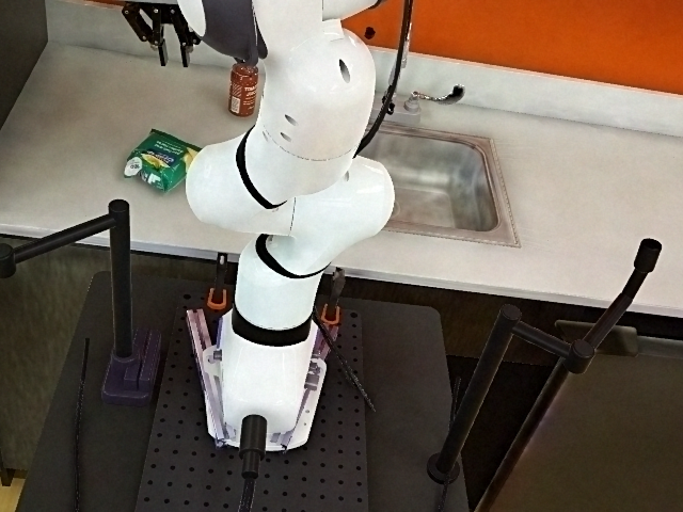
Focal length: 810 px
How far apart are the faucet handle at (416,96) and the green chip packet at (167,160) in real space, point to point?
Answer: 0.59 m.
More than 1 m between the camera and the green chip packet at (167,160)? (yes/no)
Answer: Yes.
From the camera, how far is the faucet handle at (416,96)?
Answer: 1.76 m.
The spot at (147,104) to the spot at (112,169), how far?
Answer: 0.23 m.
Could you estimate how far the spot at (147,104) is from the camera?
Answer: 1.67 m.
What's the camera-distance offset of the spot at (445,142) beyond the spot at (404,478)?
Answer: 0.64 m.
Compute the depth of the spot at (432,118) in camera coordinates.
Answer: 1.83 m.
